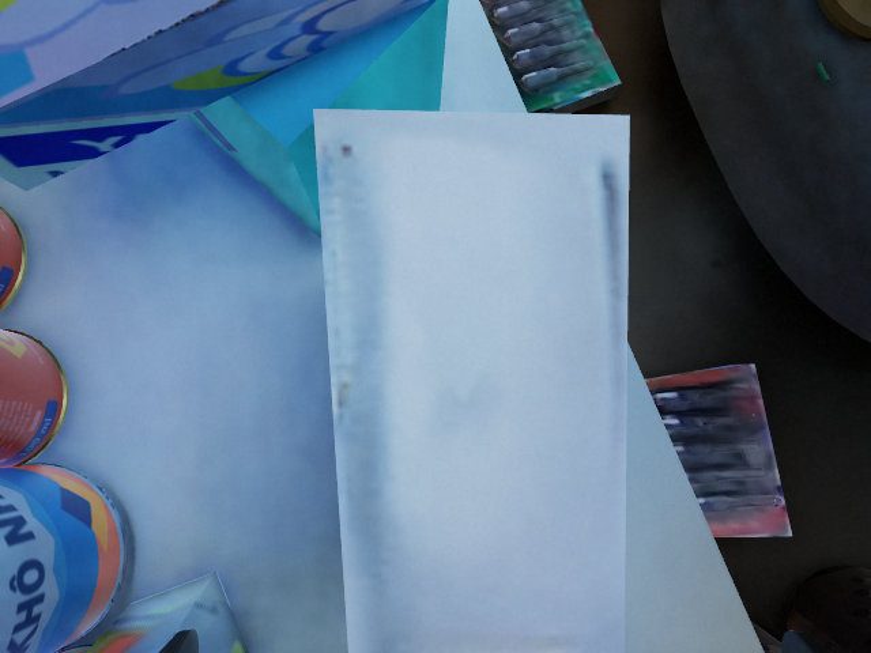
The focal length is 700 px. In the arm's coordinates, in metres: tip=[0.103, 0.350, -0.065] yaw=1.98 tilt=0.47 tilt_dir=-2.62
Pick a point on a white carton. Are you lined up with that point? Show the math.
White carton: at (438, 291)
Going straight down, the gripper lands at: (484, 576)
Error right in the picture ≈ -0.008 m
Error up in the picture ≈ 0.054 m
Picture right, in the arm's axes = (cos(yaw), sin(yaw)) = (cos(1.98), sin(1.98)) = (-0.398, 0.917)
Picture up, in the arm's axes = (-sin(yaw), cos(yaw)) = (-0.917, -0.398)
Move = error right * picture right + error up * picture up = -0.008 * (-0.398, 0.917) + 0.054 * (-0.917, -0.398) = (-0.046, -0.029) m
Goal = tip + move = (0.103, 0.350) + (-0.046, -0.029) = (0.057, 0.321) m
Length of the move = sqrt((-0.046)^2 + (-0.029)^2) = 0.054 m
Lined up (within 0.02 m)? 0.054 >= 0.02, so no
